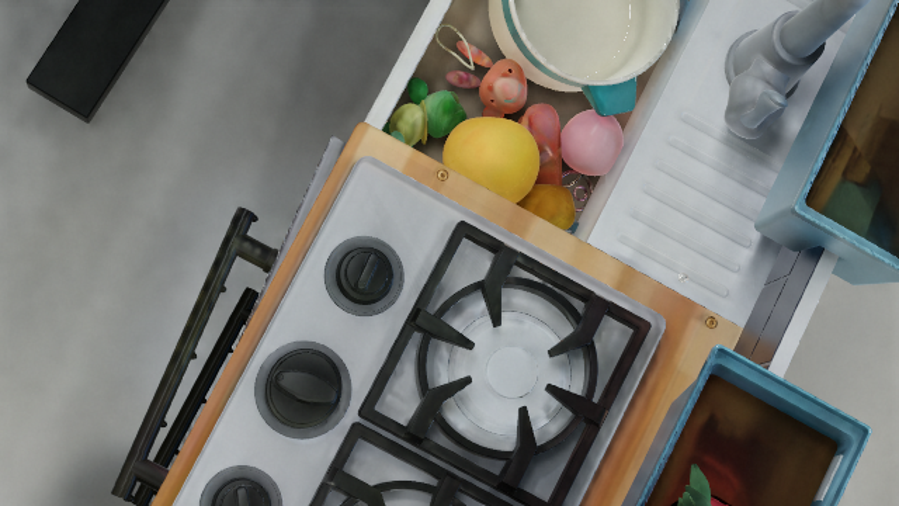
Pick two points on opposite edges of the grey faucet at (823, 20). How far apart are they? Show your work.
Physical span ~ 2.3 cm
Endpoints: (808, 4), (834, 32)
Apparent span = sqrt((834 - 808)**2 + (32 - 4)**2) = 38 px
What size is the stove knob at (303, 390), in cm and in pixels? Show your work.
Physical span ~ 4.8 cm
Endpoints: (303, 348), (303, 428)
Apparent span = 428 - 348 = 80 px
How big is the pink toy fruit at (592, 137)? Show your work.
Physical span ~ 4.3 cm
Endpoints: (576, 171), (603, 116)
Apparent span = sqrt((603 - 576)**2 + (171 - 116)**2) = 61 px
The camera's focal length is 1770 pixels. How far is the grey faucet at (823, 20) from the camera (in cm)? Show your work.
Depth = focal length * physical span / apparent span = 1770 * 2.3 / 38 = 107.1 cm
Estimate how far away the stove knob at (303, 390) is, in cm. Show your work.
Depth = focal length * physical span / apparent span = 1770 * 4.8 / 80 = 106.2 cm
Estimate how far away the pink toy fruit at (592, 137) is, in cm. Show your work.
Depth = focal length * physical span / apparent span = 1770 * 4.3 / 61 = 124.8 cm
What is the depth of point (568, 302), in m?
1.09
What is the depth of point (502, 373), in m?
1.09
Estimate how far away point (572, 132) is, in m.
1.20
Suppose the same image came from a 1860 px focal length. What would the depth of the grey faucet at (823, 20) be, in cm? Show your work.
Depth = focal length * physical span / apparent span = 1860 * 2.3 / 38 = 112.6 cm
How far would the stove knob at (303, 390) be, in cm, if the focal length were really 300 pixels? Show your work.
Depth = focal length * physical span / apparent span = 300 * 4.8 / 80 = 18.0 cm
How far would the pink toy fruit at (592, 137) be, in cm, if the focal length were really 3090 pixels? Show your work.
Depth = focal length * physical span / apparent span = 3090 * 4.3 / 61 = 217.8 cm
